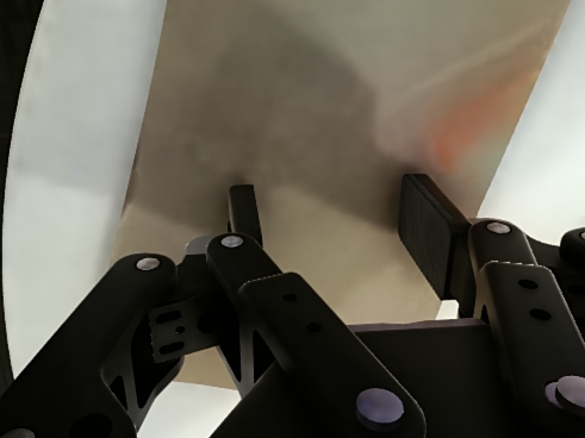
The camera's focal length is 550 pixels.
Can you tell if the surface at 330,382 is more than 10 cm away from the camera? No
